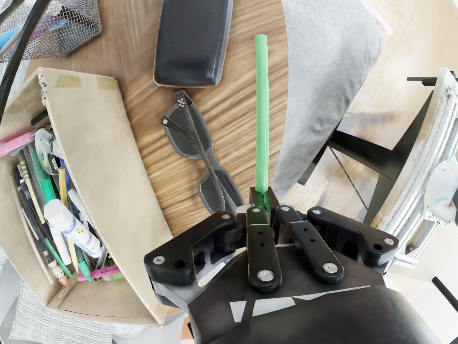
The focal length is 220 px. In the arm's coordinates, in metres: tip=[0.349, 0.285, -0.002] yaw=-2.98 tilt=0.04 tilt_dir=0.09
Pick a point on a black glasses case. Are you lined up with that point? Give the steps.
Black glasses case: pixel (182, 28)
Going straight down, the gripper lands at: (253, 175)
Offset right in the picture ~ -0.059 m
Offset up in the picture ~ 0.139 m
Picture right, in the arm's axes = (cos(yaw), sin(yaw)) = (cos(-2.98), sin(-2.98)) = (-0.987, -0.161)
Picture up, in the arm's axes = (-sin(yaw), cos(yaw)) = (0.161, -0.987)
Move = offset right * picture right + offset up * picture up = -0.059 * (-0.987, -0.161) + 0.139 * (0.161, -0.987) = (0.081, -0.128) m
New position = tip + move = (0.349, 0.285) + (0.081, -0.128) = (0.430, 0.157) m
Length of the move = sqrt(0.081**2 + (-0.128)**2) = 0.151 m
Lined up (within 0.02 m)? 0.151 >= 0.02, so no
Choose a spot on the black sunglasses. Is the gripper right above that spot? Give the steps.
Black sunglasses: pixel (197, 144)
Going straight down, the gripper lands at: (253, 175)
Offset right in the picture ~ -0.050 m
Offset up in the picture ~ 0.039 m
Picture right, in the arm's axes = (cos(yaw), sin(yaw)) = (cos(-2.98), sin(-2.98)) = (-0.987, -0.161)
Picture up, in the arm's axes = (-sin(yaw), cos(yaw)) = (0.161, -0.987)
Move = offset right * picture right + offset up * picture up = -0.050 * (-0.987, -0.161) + 0.039 * (0.161, -0.987) = (0.056, -0.030) m
New position = tip + move = (0.349, 0.285) + (0.056, -0.030) = (0.405, 0.255) m
Length of the move = sqrt(0.056**2 + (-0.030)**2) = 0.064 m
Lined up (within 0.02 m)? 0.064 >= 0.02, so no
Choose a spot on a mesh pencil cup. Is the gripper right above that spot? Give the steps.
Mesh pencil cup: pixel (67, 35)
Going straight down, the gripper lands at: (253, 175)
Offset right in the picture ~ -0.213 m
Offset up in the picture ~ 0.178 m
Picture right, in the arm's axes = (cos(yaw), sin(yaw)) = (cos(-2.98), sin(-2.98)) = (-0.987, -0.161)
Picture up, in the arm's axes = (-sin(yaw), cos(yaw)) = (0.161, -0.987)
Move = offset right * picture right + offset up * picture up = -0.213 * (-0.987, -0.161) + 0.178 * (0.161, -0.987) = (0.239, -0.141) m
New position = tip + move = (0.349, 0.285) + (0.239, -0.141) = (0.588, 0.144) m
Length of the move = sqrt(0.239**2 + (-0.141)**2) = 0.277 m
Lined up (within 0.02 m)? 0.277 >= 0.02, so no
